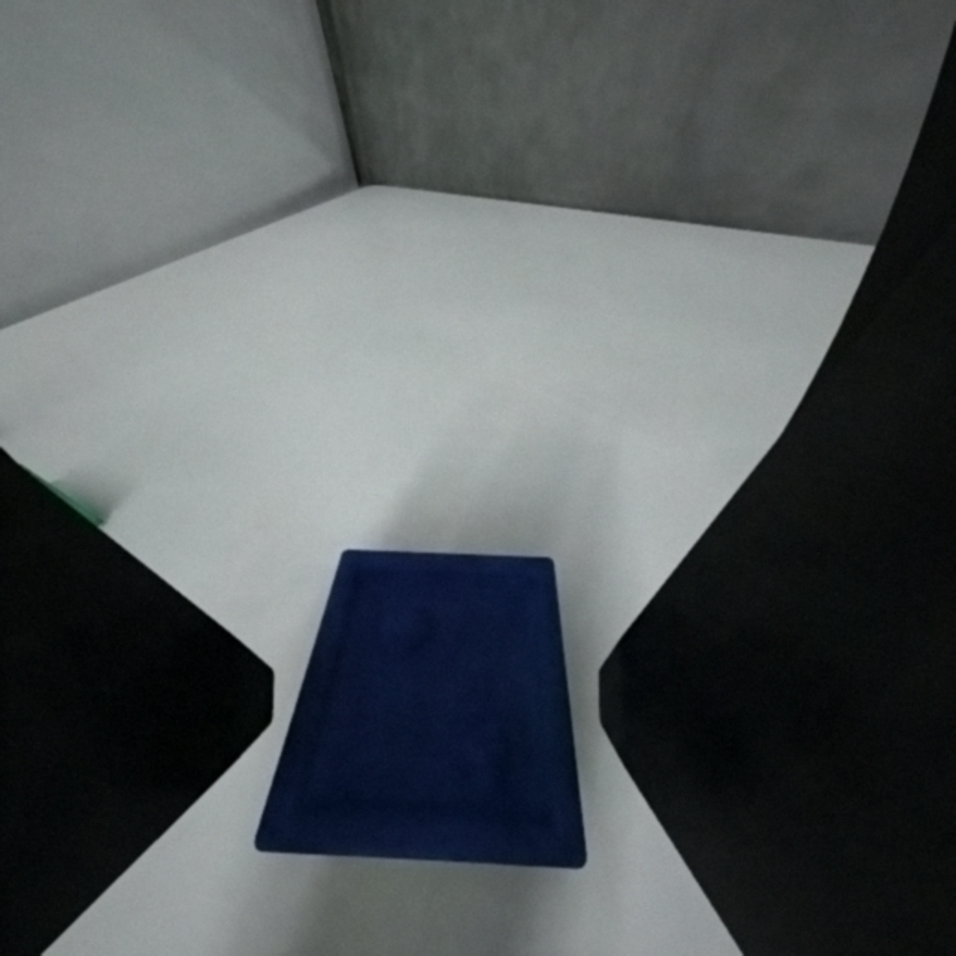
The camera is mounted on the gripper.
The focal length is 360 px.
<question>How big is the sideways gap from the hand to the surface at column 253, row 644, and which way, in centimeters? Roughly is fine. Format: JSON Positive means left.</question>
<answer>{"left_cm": 10}</answer>
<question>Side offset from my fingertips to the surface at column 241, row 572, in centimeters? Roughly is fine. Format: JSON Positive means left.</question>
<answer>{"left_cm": 12}</answer>
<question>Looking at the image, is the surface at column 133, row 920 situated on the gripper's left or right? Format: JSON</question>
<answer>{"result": "left"}</answer>
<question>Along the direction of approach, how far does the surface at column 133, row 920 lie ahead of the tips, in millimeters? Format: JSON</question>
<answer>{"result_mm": 44}</answer>
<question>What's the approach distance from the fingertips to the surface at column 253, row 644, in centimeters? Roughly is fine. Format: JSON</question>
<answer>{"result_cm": 10}</answer>
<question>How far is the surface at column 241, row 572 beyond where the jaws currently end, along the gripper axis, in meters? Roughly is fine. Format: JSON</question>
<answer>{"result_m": 0.12}</answer>
